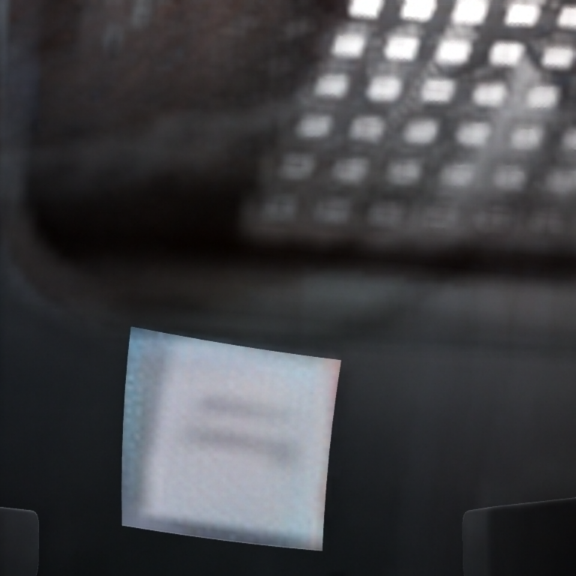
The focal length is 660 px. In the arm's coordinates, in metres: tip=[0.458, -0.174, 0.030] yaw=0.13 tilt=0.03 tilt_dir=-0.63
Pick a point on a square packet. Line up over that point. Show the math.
Square packet: pixel (235, 421)
Where the gripper would land: (257, 459)
Error right in the picture ≈ -0.006 m
Error up in the picture ≈ 0.009 m
Picture right, in the arm's axes = (cos(yaw), sin(yaw)) = (cos(0.13), sin(0.13)) = (0.992, 0.130)
Picture up, in the arm's axes = (-sin(yaw), cos(yaw)) = (-0.130, 0.992)
Move = error right * picture right + error up * picture up = -0.006 * (0.992, 0.130) + 0.009 * (-0.130, 0.992) = (-0.007, 0.008) m
Goal = tip + move = (0.458, -0.174) + (-0.007, 0.008) = (0.451, -0.166) m
Length of the move = sqrt((-0.007)^2 + 0.008^2) = 0.011 m
Lined up to begin with (within 0.02 m)? 0.011 < 0.02, so yes
